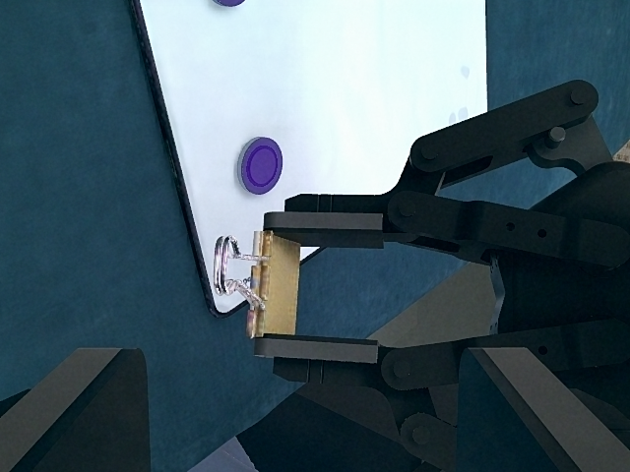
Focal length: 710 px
The yellow binder clip seen at (278, 261), pixel (387, 55): which is nearer to the fingertips? -> the yellow binder clip seen at (278, 261)
Shift the hand to face the purple magnet seen at (263, 158): how much over and up or down? -> left by 2.6 centimetres, up by 1.8 centimetres
Give the along-axis distance from the fingertip plane to the purple magnet seen at (263, 158). -> 29.8 centimetres
up or down, tool frame, gripper line to pixel (160, 115), how far -> up by 4.0 centimetres
vertical gripper-frame offset to pixel (570, 225)? -> up by 0.7 centimetres
Left or right: which way must the jaws travel to line up with pixel (570, 225)? -> right
Would the hand remain short of pixel (570, 225) following a 5.3 centimetres forward move along its axis? Write 1 for yes and 0 for no. -> 1
By how much, and which way, is pixel (160, 115) off to the side of the gripper? -> left by 6.9 centimetres
